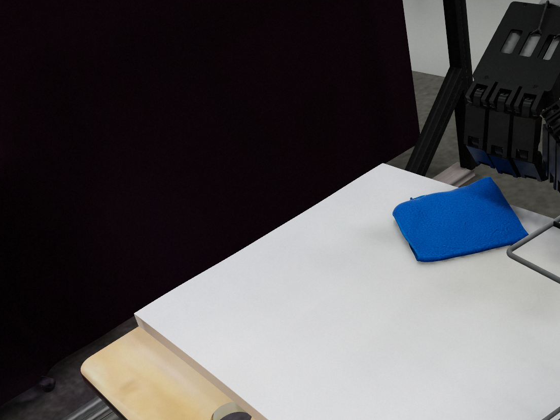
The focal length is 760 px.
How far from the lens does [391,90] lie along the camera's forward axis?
2521 millimetres

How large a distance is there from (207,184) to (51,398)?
0.706 m

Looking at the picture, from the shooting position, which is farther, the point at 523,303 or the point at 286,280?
the point at 286,280

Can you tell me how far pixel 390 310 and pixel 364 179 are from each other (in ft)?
1.154

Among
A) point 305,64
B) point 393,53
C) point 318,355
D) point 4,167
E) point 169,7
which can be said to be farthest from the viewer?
point 393,53

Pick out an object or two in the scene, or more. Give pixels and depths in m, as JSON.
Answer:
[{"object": "blue folded towel", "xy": [475, 203], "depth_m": 1.088}]

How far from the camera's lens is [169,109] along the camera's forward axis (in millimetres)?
2020

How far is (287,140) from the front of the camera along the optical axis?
2315mm

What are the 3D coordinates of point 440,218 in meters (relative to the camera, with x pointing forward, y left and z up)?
(1.085, -0.228, -0.012)

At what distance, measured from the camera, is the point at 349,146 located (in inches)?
97.53

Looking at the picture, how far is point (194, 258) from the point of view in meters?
2.218

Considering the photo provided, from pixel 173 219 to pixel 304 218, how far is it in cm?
99.8

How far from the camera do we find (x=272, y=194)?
2333mm

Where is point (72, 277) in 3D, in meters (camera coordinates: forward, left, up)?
(1.958, 0.530, -0.173)

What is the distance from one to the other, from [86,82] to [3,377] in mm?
739

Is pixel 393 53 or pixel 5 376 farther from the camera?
pixel 393 53

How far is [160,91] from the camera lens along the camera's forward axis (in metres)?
1.989

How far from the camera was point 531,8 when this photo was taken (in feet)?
3.299
